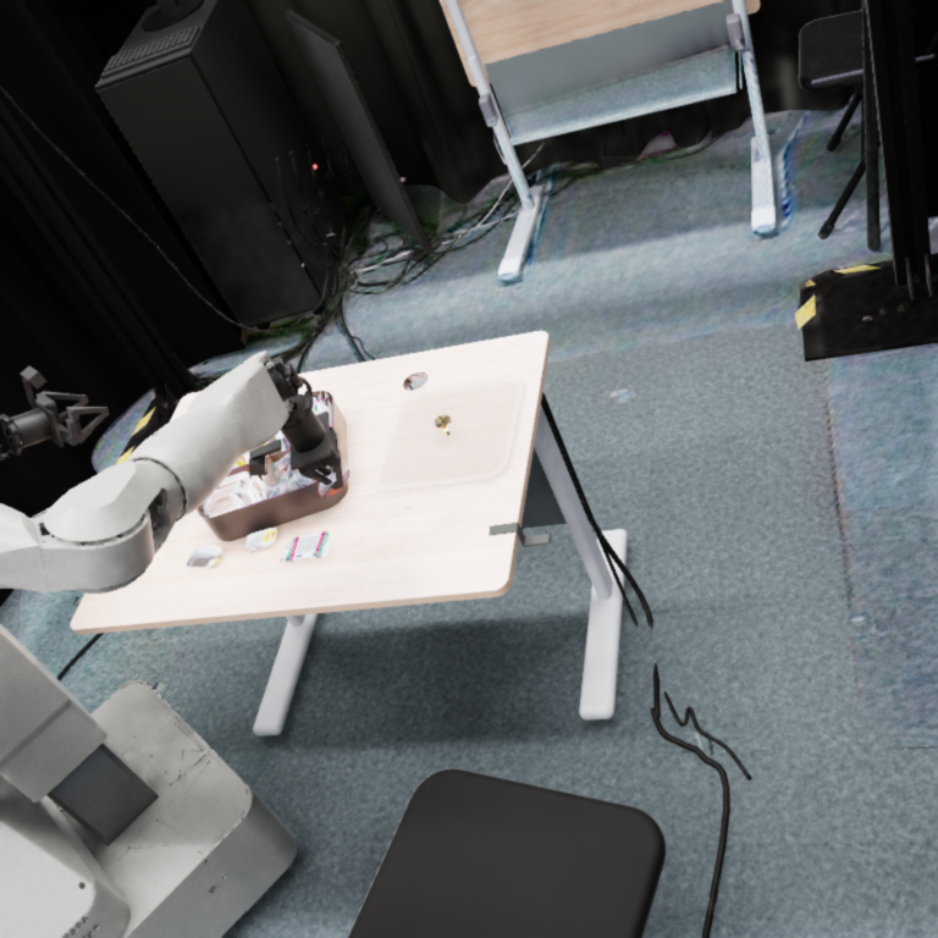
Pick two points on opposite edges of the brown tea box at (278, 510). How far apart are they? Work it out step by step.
Real size ≈ 23.6 cm
Edge pixels: (206, 524), (343, 498)
Apparent size = √((343 - 206)² + (524 - 498)²) = 139 px
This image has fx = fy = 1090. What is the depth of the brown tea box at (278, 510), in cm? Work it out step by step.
Depth = focal length × real size / apparent size = 1090 × 23.6 / 139 = 185.1 cm
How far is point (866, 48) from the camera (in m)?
2.435
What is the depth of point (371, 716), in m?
2.312
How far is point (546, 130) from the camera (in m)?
3.269
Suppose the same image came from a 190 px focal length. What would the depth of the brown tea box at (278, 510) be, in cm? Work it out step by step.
Depth = focal length × real size / apparent size = 190 × 23.6 / 139 = 32.3 cm
